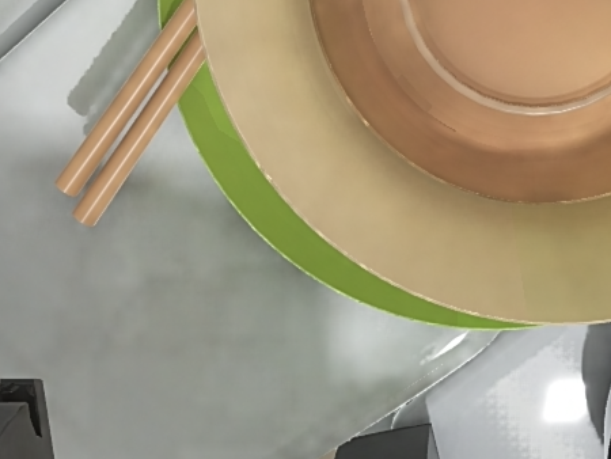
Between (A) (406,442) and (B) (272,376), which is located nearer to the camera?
(B) (272,376)

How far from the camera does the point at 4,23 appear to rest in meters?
0.418

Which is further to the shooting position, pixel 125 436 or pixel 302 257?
pixel 125 436

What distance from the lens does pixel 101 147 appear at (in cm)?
36.1

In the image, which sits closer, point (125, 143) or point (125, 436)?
point (125, 143)

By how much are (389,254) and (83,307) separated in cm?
15.8

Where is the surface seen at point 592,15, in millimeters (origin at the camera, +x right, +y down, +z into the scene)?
(82, -61, 343)

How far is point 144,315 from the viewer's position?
16.39 inches

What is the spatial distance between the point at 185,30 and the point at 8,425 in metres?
0.273

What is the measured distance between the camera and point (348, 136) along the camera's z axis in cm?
32.8

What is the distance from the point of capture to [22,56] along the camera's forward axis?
40.3 centimetres

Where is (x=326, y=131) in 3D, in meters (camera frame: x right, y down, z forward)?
(0.006, -0.026, 0.321)

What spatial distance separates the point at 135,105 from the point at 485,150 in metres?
0.102

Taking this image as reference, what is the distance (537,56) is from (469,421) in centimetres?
41.2

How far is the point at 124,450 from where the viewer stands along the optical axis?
1.406ft

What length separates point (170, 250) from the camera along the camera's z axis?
16.13 inches

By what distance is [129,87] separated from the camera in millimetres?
356
